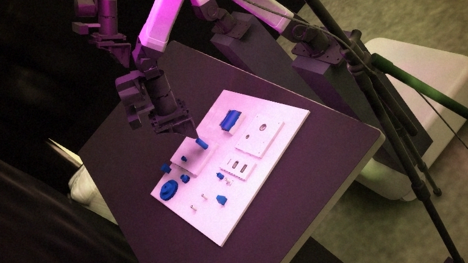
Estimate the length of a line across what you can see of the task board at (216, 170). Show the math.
Real size ≈ 38.2 cm
Endpoints: (185, 219), (264, 99)
Apparent size = √((264 - 185)² + (219 - 99)²) = 144 px
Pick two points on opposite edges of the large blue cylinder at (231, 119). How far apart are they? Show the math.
Real size ≈ 5.9 cm
Endpoints: (225, 129), (237, 111)
Apparent size = √((237 - 225)² + (129 - 111)²) = 22 px
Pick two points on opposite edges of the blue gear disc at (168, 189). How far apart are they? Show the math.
Real size ≈ 6.4 cm
Endpoints: (160, 198), (176, 182)
Apparent size = √((176 - 160)² + (198 - 182)²) = 23 px
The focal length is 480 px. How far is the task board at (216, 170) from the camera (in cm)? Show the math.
Depth = focal length · real size / apparent size = 480 · 38.2 / 144 = 127.3 cm
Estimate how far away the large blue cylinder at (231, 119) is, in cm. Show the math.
Depth = focal length · real size / apparent size = 480 · 5.9 / 22 = 128.7 cm
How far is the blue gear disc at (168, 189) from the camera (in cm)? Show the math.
Depth = focal length · real size / apparent size = 480 · 6.4 / 23 = 133.6 cm
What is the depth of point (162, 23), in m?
1.086
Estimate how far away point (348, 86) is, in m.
1.269
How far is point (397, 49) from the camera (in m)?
1.856
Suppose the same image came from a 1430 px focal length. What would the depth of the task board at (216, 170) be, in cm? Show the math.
Depth = focal length · real size / apparent size = 1430 · 38.2 / 144 = 379.3 cm
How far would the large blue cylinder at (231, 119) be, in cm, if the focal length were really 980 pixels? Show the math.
Depth = focal length · real size / apparent size = 980 · 5.9 / 22 = 262.8 cm
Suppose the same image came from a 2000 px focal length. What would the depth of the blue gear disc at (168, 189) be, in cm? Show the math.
Depth = focal length · real size / apparent size = 2000 · 6.4 / 23 = 556.5 cm
